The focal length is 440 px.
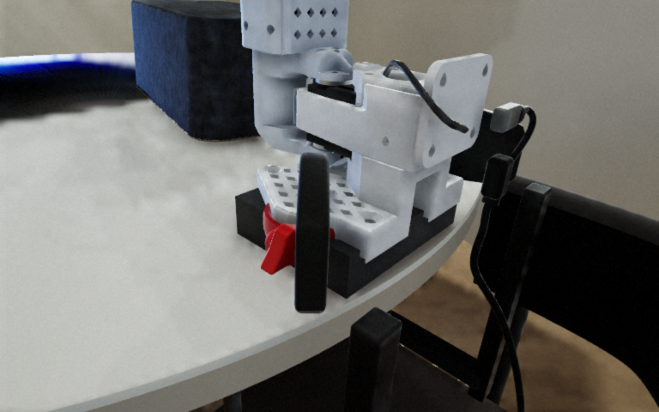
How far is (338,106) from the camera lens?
20.2cm

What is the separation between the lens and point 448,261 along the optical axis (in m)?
1.541

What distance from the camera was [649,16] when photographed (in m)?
1.050

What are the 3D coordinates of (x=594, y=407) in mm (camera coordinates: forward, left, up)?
(1025, -621, -472)

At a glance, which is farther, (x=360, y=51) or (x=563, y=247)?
(x=360, y=51)

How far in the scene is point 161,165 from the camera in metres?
0.319

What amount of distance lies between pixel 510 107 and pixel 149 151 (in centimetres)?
26.6

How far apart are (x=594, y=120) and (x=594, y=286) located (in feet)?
3.333

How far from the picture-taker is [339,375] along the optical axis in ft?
1.660

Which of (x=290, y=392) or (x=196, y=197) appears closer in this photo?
(x=196, y=197)

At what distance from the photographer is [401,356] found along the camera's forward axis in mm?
536

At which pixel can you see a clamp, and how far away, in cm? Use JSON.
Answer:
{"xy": [315, 200], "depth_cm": 14.5}

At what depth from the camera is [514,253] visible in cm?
26.5

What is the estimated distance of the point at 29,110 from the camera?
1.393ft

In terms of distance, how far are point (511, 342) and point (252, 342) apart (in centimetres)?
13.9

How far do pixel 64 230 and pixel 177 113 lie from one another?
185 millimetres

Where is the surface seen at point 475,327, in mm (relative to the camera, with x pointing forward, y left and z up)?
(1248, -417, -346)

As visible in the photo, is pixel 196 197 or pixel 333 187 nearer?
pixel 333 187
